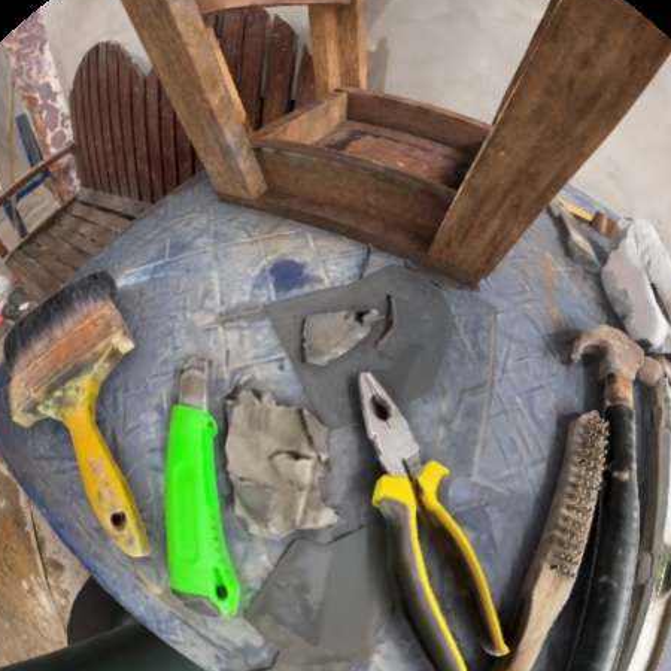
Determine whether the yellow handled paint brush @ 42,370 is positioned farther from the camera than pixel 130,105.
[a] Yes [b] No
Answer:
[b]
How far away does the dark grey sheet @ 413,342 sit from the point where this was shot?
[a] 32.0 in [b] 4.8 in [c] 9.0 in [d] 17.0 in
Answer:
[c]
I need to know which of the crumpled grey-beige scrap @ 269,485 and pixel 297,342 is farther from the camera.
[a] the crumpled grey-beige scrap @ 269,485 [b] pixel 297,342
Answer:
[b]
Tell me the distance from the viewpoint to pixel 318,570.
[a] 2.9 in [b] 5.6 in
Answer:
[b]
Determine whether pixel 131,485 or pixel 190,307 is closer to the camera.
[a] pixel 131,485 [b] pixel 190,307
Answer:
[a]
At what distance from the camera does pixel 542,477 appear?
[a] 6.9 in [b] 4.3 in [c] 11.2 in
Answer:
[a]
